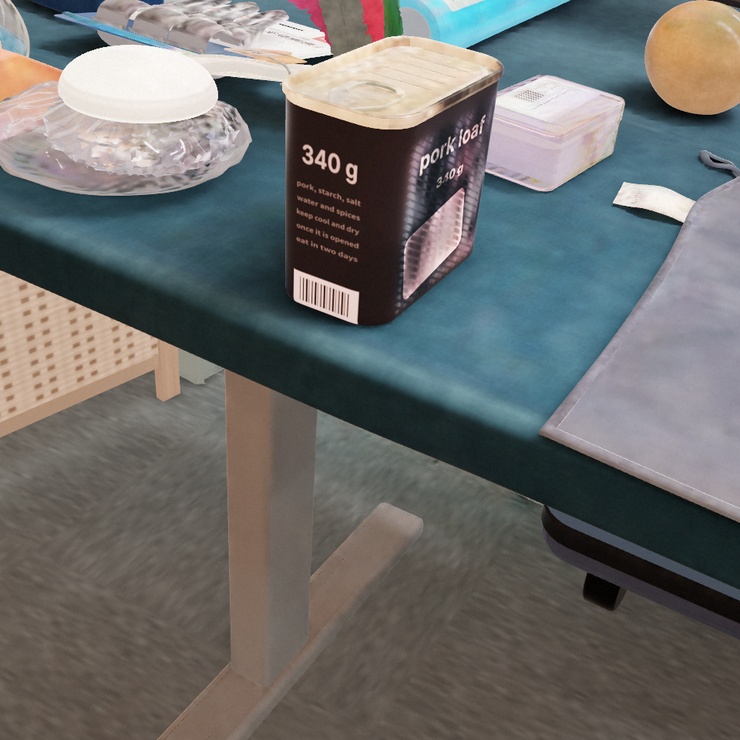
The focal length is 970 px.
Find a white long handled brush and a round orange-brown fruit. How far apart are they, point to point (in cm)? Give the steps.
White long handled brush: at (114, 92), depth ~ 41.1 cm
Round orange-brown fruit: at (686, 45), depth ~ 59.3 cm
Difference across the image ~ 28.9 cm
Depth difference = 59.3 - 41.1 = 18.2 cm
Distance = sqrt(difference across the image**2 + depth difference**2) = sqrt(28.9**2 + 18.2**2) = 34.2 cm
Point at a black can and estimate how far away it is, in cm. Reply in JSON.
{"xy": [387, 199], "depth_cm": 33.6}
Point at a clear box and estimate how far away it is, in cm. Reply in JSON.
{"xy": [566, 136], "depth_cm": 47.9}
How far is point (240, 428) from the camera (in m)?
0.884
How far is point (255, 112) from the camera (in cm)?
52.8
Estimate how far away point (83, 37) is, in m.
0.592
